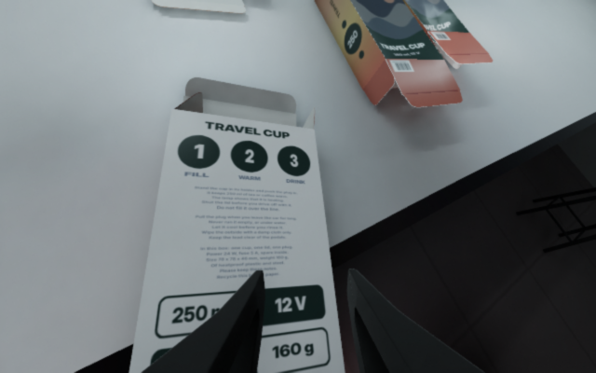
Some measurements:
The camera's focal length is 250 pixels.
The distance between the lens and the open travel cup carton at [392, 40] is 35.0cm.
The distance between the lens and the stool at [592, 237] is 128.9cm.
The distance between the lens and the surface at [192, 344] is 5.7cm.
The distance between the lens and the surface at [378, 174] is 29.6cm.
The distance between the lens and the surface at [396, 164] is 31.3cm.
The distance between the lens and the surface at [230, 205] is 16.7cm.
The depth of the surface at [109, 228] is 18.7cm.
